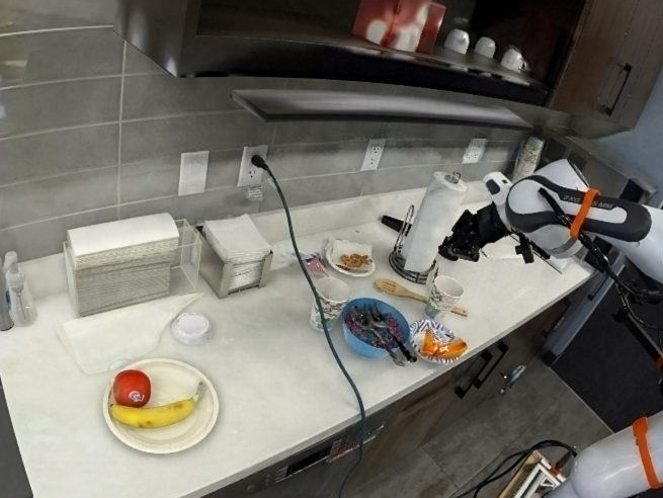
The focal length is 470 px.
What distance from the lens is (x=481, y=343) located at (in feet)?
4.14

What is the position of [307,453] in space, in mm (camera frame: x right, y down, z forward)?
(-45, 425, 907)

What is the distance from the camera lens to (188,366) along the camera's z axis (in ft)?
2.96

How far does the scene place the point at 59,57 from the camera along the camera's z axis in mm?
709

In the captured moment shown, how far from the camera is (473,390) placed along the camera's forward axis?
5.670 feet

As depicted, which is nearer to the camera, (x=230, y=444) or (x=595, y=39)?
(x=230, y=444)

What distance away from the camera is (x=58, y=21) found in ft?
2.19

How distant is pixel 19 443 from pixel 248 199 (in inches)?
32.59

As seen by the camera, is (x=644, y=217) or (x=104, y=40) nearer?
(x=644, y=217)

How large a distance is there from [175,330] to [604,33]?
5.013ft

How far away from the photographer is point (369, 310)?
3.865 feet

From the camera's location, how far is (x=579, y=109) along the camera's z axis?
1415 millimetres

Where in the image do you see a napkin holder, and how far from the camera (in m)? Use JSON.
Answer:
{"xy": [212, 265], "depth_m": 1.115}

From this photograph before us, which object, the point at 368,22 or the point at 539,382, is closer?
the point at 368,22

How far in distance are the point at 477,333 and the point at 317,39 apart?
36.93 inches

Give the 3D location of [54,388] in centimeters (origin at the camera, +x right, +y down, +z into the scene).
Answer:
(-54.7, 26.8, 78.0)

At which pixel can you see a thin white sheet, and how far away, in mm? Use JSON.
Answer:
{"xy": [97, 355], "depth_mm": 876}

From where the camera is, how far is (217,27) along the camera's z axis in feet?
2.02

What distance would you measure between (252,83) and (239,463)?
2.677ft
